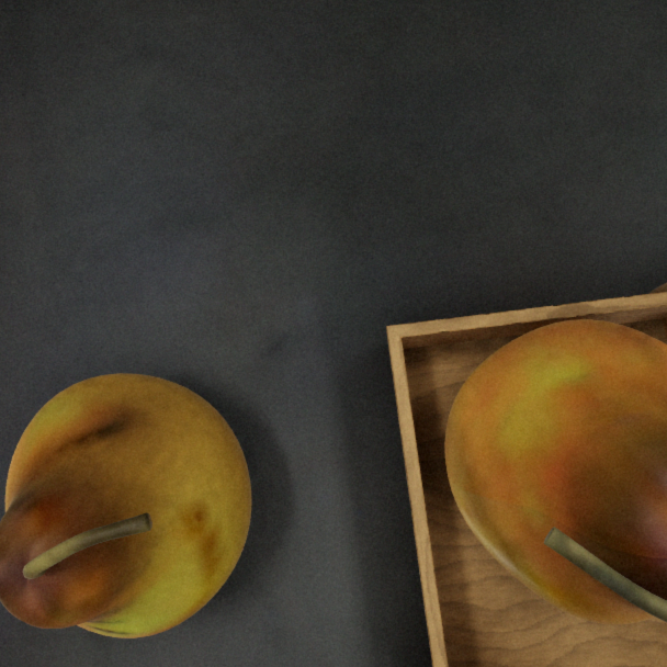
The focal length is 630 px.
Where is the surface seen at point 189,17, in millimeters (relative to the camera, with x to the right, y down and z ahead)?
(-62, -135, 253)

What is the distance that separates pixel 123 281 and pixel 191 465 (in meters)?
0.095

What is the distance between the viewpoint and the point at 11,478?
17.5 centimetres

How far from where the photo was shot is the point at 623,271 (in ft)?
0.733

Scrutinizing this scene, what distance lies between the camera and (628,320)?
0.212 m

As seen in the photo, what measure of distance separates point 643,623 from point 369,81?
205 mm

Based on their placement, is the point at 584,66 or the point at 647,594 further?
the point at 584,66

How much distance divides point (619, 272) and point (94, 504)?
182mm

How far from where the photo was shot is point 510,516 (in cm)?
16.0

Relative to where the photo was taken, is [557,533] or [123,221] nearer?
[557,533]

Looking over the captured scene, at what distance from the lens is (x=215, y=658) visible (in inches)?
8.63

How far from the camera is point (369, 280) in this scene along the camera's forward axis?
9.10 inches

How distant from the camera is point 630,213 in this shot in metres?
0.226

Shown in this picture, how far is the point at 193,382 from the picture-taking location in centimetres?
23.2

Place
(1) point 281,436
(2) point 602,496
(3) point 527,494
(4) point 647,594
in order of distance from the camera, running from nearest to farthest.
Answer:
(4) point 647,594 < (2) point 602,496 < (3) point 527,494 < (1) point 281,436

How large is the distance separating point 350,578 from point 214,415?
7.3 centimetres

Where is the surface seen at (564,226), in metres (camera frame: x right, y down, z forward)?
(0.081, -0.039, 0.227)
